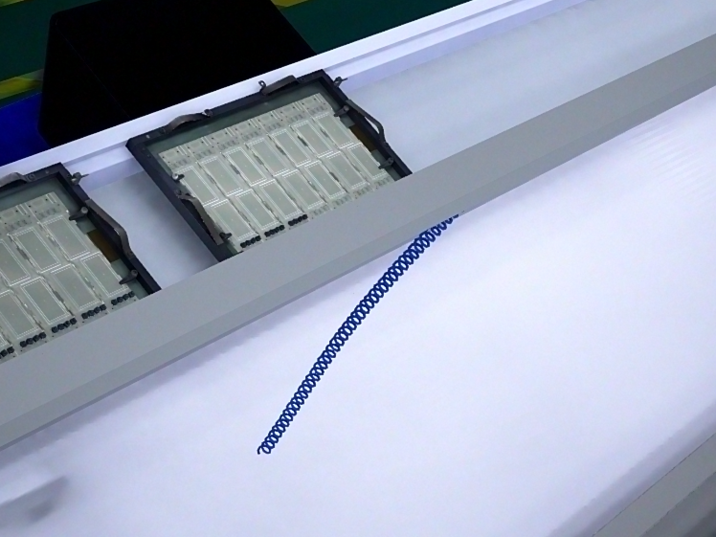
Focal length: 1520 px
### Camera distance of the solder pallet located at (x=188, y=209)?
The distance from the camera to the solder pallet located at (x=188, y=209) is 1.88 m.

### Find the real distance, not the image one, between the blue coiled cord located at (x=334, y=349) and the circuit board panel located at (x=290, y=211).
Taking depth into account, the blue coiled cord located at (x=334, y=349) and the circuit board panel located at (x=290, y=211) are 0.73 m apart.

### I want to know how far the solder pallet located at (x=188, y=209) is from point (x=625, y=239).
distance from the solder pallet located at (x=188, y=209) to point (x=625, y=239) is roughly 0.78 m

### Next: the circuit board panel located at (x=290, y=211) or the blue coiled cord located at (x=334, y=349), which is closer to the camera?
Comparing how far the circuit board panel located at (x=290, y=211) and the blue coiled cord located at (x=334, y=349) are from the camera, the nearer is the blue coiled cord.

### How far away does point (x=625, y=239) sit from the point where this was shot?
The range from the camera to point (x=625, y=239) is 2.35 m.

